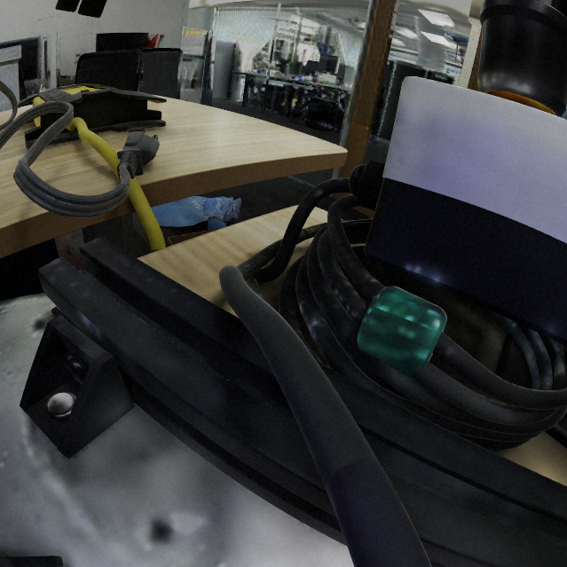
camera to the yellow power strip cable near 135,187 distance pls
19.0 cm
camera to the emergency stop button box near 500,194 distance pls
6.9 cm
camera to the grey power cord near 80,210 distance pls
11.1 cm
